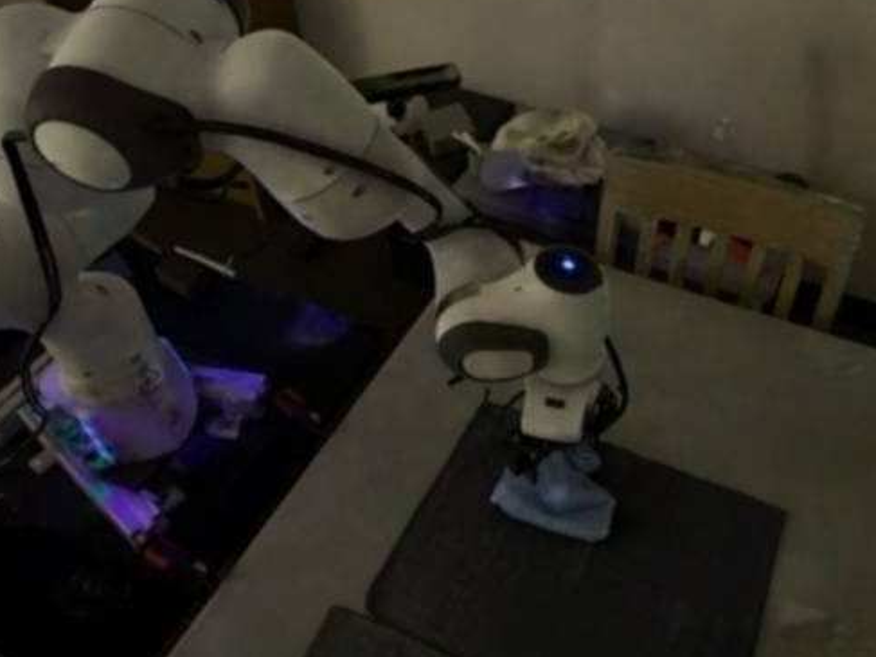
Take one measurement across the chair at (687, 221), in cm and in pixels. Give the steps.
Real size ≈ 41.7 cm
Edges: (600, 194), (850, 271)
Size in the image = √((850 - 600)² + (271 - 194)²) = 262 px
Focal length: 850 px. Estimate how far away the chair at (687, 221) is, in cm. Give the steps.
Distance from the camera = focal length × real size / size in the image = 850 × 41.7 / 262 = 135.3 cm
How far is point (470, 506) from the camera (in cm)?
108.0
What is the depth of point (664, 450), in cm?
114.4
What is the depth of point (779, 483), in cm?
111.0
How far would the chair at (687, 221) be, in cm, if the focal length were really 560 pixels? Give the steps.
Distance from the camera = focal length × real size / size in the image = 560 × 41.7 / 262 = 89.1 cm
